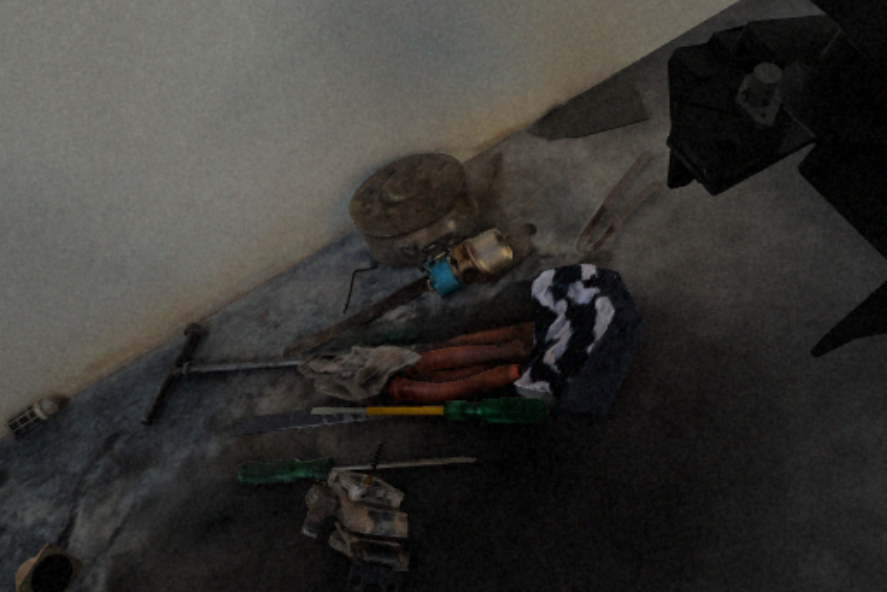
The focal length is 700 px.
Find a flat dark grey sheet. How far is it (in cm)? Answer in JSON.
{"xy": [623, 99], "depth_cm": 100.7}
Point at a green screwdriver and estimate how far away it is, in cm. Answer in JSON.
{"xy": [509, 411], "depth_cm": 63.0}
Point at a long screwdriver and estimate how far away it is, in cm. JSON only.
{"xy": [256, 475], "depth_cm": 65.9}
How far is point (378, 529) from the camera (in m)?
0.55
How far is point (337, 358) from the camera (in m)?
0.75
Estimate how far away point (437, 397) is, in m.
0.67
